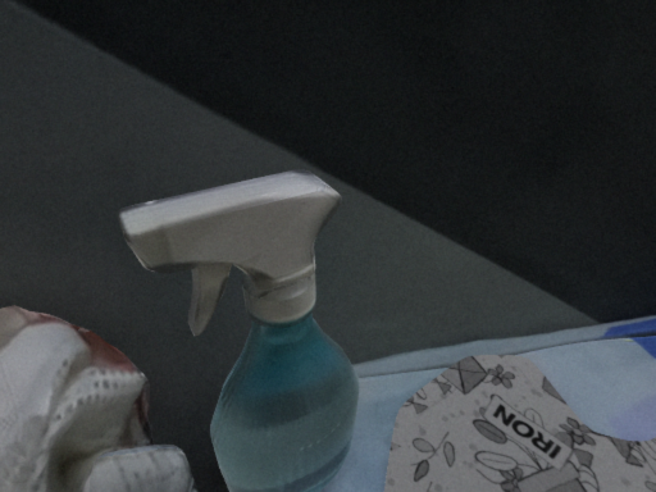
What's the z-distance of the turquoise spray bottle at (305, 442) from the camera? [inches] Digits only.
8.3

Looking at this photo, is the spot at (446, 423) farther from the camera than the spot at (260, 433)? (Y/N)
Y

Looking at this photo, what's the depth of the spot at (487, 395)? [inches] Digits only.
12.7

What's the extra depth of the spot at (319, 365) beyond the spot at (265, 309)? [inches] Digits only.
1.3

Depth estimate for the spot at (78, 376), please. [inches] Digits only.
8.9

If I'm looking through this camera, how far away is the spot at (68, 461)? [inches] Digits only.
8.9

